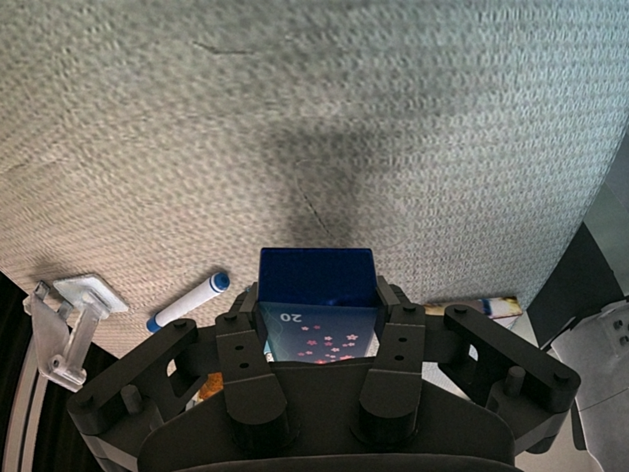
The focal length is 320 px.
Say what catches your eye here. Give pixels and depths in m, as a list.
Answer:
- phone stand (68, 371): 0.206 m

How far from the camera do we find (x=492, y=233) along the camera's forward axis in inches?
8.44

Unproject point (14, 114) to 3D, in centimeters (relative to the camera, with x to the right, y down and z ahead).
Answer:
(-17.8, -7.2, 12.0)

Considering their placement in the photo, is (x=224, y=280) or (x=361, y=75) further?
(x=224, y=280)

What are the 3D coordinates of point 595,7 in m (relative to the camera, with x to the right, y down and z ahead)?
(0.140, -0.114, 0.085)

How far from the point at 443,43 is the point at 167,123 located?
0.447 ft

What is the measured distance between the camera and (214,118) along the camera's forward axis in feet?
0.469

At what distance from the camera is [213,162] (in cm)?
16.3

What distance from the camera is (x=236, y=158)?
16.2cm

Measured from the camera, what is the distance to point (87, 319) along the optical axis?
0.242 metres

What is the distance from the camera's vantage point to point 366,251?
0.148m

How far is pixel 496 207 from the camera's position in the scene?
19.3 cm

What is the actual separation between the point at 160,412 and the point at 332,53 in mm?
150

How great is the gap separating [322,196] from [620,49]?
0.205m

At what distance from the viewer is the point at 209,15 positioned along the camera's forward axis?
10.5 centimetres

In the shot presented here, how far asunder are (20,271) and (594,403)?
31.37 inches

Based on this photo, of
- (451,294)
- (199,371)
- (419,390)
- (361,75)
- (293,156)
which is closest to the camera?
(419,390)

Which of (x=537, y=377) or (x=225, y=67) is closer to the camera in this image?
(x=537, y=377)
